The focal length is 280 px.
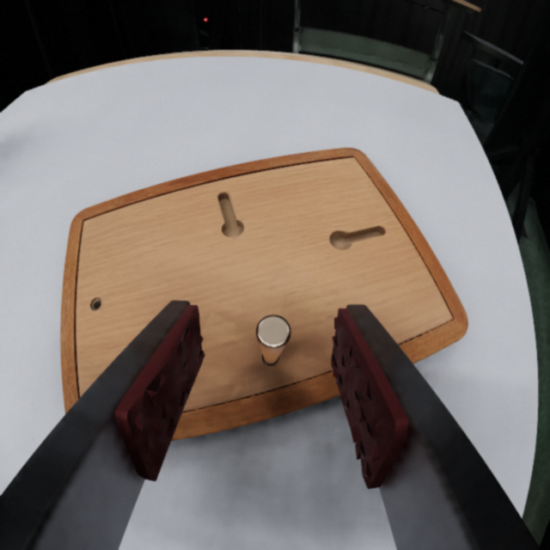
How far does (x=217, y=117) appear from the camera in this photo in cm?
20.7

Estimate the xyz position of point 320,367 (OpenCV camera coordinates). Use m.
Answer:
(0.016, 0.032, 0.094)

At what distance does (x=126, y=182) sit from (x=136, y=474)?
0.18 metres

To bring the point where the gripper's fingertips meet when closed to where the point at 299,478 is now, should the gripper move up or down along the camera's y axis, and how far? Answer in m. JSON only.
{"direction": "down", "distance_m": 0.065}

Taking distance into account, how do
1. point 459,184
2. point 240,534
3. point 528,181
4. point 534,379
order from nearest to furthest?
1. point 240,534
2. point 534,379
3. point 459,184
4. point 528,181

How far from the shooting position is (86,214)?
12.7 centimetres

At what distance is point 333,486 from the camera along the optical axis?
90mm

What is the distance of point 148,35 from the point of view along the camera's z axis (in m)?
1.03

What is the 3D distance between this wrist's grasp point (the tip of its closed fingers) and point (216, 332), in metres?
0.04

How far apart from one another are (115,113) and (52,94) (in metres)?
0.24

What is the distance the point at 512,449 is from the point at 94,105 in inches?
18.43

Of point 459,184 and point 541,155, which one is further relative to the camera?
point 541,155

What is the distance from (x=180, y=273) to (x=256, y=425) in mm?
70

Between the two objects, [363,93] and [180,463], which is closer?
[180,463]

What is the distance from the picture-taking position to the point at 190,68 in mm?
274

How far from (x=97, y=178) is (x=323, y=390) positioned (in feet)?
0.67

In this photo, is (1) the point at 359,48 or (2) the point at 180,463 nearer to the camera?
(2) the point at 180,463

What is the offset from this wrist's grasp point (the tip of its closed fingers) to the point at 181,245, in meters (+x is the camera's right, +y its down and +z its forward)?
(-0.039, -0.028, 0.047)

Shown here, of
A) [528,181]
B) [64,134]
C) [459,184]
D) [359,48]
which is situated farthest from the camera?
[359,48]

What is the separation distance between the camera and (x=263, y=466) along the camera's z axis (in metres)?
0.10

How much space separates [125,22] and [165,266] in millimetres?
1468

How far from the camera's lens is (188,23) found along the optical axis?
111.1 centimetres

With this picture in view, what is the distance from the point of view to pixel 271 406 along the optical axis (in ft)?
0.29

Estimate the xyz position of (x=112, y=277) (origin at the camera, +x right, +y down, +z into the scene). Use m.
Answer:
(-0.071, 0.001, 0.110)

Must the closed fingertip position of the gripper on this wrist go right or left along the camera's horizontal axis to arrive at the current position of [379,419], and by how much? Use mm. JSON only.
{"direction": "right", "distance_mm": 17}

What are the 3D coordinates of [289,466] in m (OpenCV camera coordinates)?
(0.006, 0.076, 0.095)

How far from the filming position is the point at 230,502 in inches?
3.40
